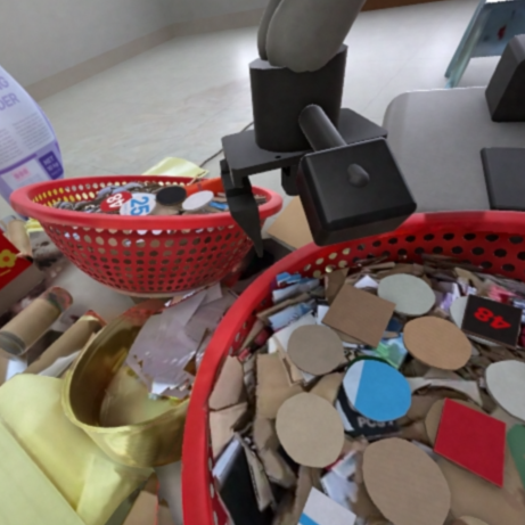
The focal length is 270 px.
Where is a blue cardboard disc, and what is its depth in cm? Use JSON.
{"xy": [391, 392], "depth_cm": 24.7}
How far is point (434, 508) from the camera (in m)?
0.200
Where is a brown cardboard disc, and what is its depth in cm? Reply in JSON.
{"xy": [319, 428], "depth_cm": 24.4}
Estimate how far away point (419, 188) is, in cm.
37.9
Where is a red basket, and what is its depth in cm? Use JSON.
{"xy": [21, 198], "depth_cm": 37.0}
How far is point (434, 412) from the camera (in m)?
0.239
